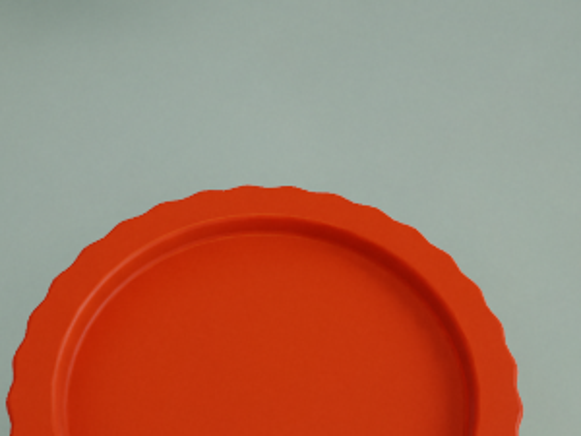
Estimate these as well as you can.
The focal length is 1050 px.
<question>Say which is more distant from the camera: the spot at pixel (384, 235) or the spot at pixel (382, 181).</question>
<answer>The spot at pixel (382, 181)</answer>
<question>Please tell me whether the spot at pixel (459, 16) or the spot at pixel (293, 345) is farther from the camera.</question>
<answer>The spot at pixel (459, 16)</answer>
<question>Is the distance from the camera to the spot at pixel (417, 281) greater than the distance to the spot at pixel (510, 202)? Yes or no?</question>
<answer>No</answer>
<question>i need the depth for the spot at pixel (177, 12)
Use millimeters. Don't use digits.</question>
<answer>Two hundred thirty-five millimetres</answer>
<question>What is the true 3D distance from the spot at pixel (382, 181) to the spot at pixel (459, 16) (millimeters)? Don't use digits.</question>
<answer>Forty-six millimetres</answer>
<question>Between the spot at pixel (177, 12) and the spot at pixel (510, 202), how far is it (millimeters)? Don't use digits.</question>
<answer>Eighty-six millimetres</answer>
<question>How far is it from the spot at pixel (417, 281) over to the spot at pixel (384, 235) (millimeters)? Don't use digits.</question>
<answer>Six millimetres</answer>
